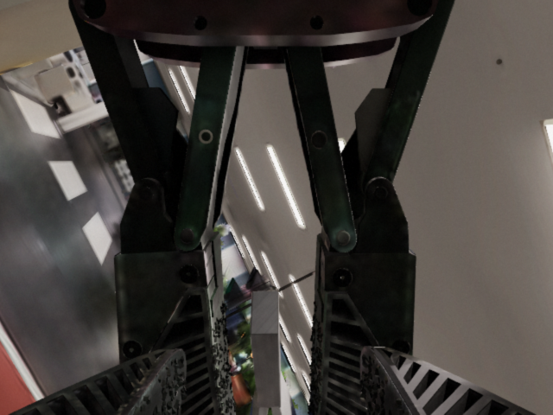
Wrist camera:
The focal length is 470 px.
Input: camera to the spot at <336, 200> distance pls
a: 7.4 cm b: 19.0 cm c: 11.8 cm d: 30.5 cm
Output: c
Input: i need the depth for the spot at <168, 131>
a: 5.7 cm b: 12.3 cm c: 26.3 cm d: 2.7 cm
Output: b
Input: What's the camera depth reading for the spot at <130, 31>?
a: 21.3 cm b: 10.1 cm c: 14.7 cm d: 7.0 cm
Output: b
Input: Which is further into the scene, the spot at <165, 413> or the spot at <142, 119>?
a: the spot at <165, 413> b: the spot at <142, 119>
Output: b
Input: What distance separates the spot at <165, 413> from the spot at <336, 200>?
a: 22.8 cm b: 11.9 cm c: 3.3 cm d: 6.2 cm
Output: d
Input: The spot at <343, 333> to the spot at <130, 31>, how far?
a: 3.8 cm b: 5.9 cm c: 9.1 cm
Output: c
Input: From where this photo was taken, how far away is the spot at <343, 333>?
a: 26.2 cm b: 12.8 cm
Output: b
